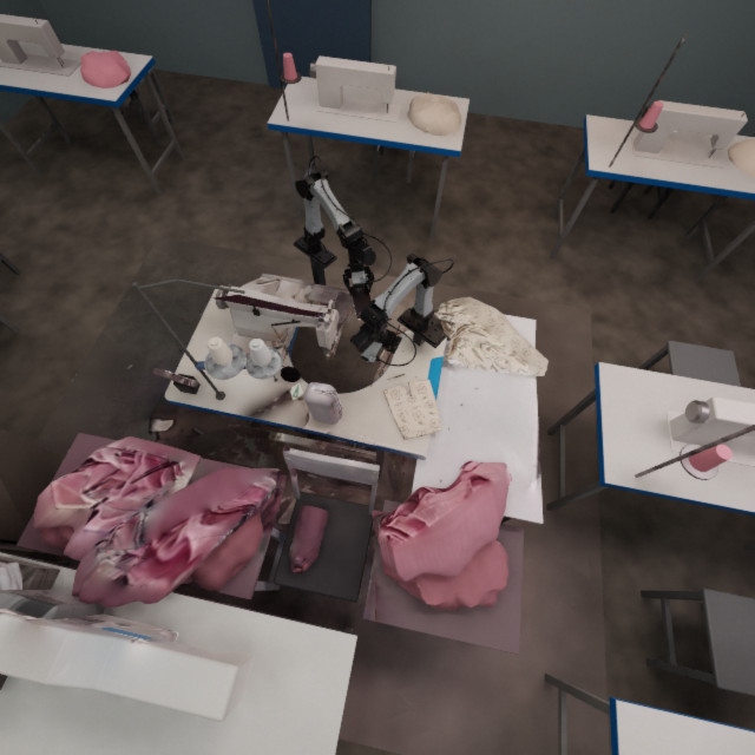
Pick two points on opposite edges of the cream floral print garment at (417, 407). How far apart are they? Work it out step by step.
Physical size ~ 18.9 cm
Edge pixels: (392, 415), (436, 402)
Apparent size = sqrt((436 - 392)**2 + (415 - 402)**2) = 46 px
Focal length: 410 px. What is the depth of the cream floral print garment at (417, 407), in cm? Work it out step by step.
Distance from the camera = focal length * physical size / apparent size = 410 * 18.9 / 46 = 168.5 cm
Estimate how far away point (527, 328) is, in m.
1.95
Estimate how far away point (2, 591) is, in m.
1.16
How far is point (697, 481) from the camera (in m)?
1.59
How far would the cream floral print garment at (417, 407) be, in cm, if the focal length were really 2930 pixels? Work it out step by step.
Distance from the camera = focal length * physical size / apparent size = 2930 * 18.9 / 46 = 1203.8 cm
